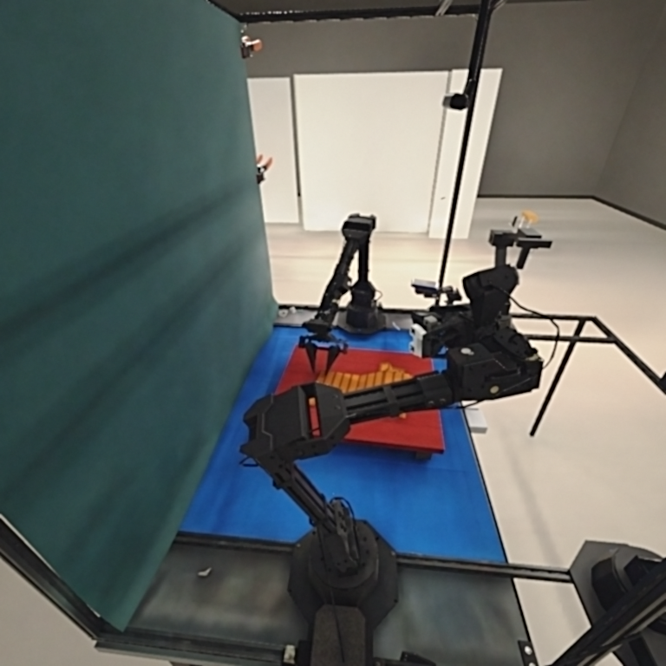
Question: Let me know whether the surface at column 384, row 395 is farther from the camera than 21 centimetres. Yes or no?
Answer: yes

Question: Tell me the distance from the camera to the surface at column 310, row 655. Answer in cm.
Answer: 54.3

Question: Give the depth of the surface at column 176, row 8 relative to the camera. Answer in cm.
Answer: 72.6

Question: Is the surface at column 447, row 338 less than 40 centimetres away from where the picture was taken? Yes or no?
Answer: no

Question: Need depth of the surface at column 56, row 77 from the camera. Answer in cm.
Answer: 46.0

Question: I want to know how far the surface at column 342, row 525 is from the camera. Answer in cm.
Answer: 56.4

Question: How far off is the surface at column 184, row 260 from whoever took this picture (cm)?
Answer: 79.7

